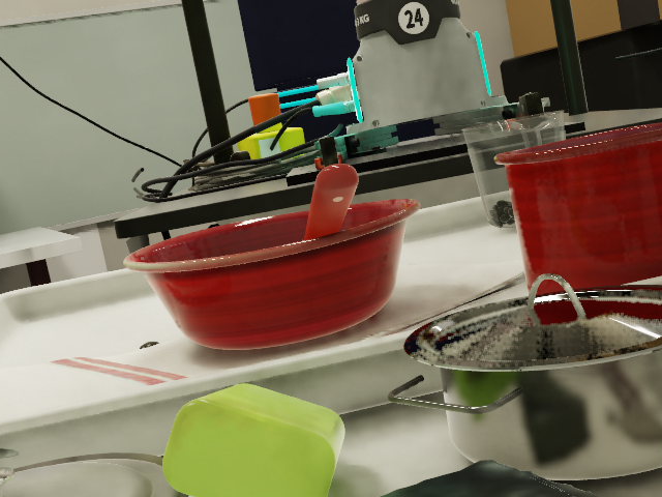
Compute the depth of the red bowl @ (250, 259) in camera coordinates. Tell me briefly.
Its depth is about 424 millimetres.

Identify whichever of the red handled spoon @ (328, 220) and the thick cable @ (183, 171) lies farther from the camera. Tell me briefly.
The thick cable sits farther back.

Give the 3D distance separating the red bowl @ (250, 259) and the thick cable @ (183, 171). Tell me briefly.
My estimate is 748 millimetres.

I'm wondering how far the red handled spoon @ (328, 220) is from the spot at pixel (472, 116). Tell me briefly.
Around 710 millimetres.

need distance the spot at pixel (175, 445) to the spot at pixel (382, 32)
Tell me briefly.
That's roughly 836 millimetres.

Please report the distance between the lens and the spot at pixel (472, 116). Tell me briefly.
Maybe 1093 millimetres.

